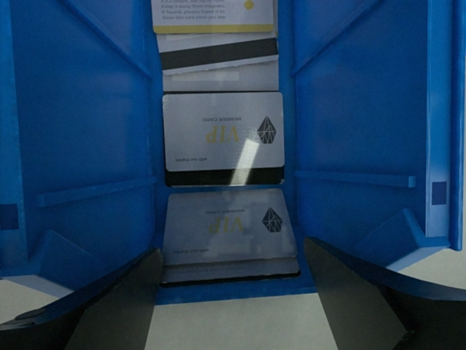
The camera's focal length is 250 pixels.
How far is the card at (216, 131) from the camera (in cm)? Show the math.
Real size ≈ 8.6 cm
Edge pixels: (164, 133), (283, 129)
Size in the image = sqrt((283 - 164)^2 + (133 - 129)^2) = 119 px
Distance = focal length * real size / size in the image = 250 * 8.6 / 119 = 18.1 cm
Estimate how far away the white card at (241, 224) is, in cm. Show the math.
Real size ≈ 8.6 cm
Edge pixels: (164, 230), (290, 221)
Size in the image = sqrt((290 - 164)^2 + (230 - 221)^2) = 126 px
Distance = focal length * real size / size in the image = 250 * 8.6 / 126 = 17.1 cm
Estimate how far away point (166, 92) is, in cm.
18.0
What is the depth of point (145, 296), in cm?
12.1
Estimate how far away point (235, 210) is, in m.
0.18
